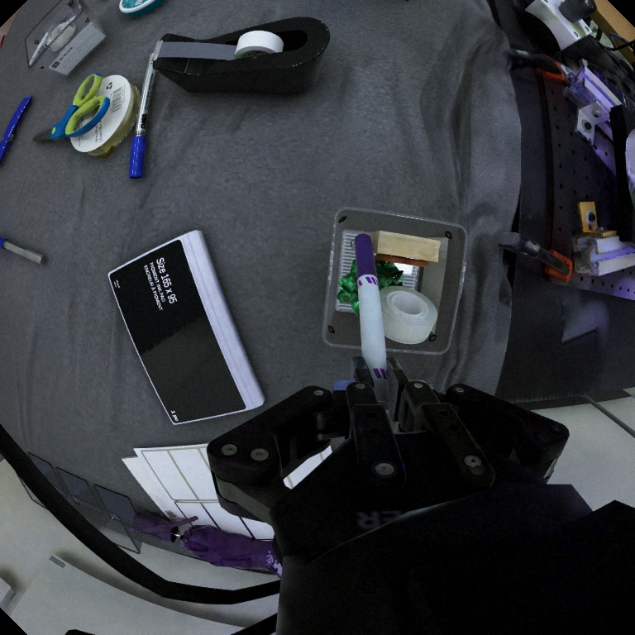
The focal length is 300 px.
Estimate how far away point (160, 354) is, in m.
0.28
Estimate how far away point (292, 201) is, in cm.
26.3
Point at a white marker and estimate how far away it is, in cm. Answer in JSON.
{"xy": [369, 343], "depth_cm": 16.5}
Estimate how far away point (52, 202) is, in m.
0.26
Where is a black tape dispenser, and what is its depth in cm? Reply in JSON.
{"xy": [215, 65], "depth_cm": 18.6}
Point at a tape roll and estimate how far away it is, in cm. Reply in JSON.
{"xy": [258, 47], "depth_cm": 16.9}
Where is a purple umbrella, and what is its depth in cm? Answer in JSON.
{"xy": [255, 553], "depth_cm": 35.1}
